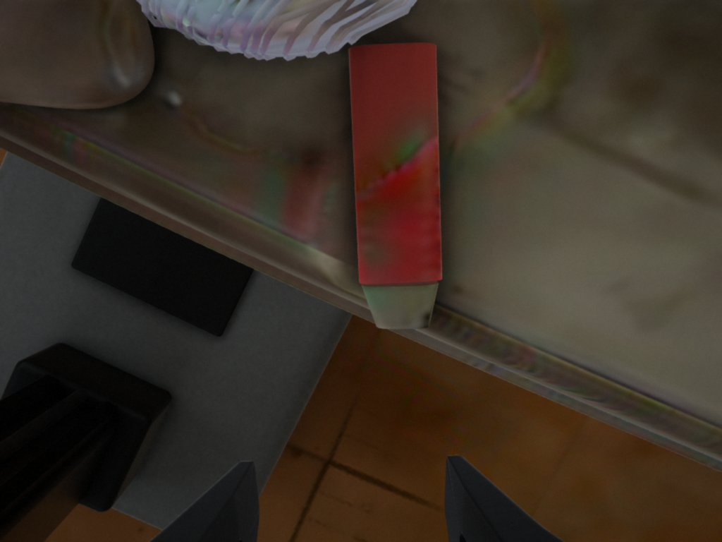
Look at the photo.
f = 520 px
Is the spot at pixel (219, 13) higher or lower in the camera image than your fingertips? higher
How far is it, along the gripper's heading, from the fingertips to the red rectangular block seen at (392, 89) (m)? roughly 0.067 meters
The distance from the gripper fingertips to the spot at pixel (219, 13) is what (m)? roughly 0.105 meters
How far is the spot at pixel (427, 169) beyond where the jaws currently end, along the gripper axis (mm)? roughly 63 millimeters
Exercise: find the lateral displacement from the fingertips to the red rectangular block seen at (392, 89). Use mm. right 12 millimeters
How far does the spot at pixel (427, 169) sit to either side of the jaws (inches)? right 0.9 inches
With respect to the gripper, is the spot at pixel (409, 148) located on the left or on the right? right
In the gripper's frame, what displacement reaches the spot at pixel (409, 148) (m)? right 0.017 meters, up 0.060 meters, forward 0.064 meters
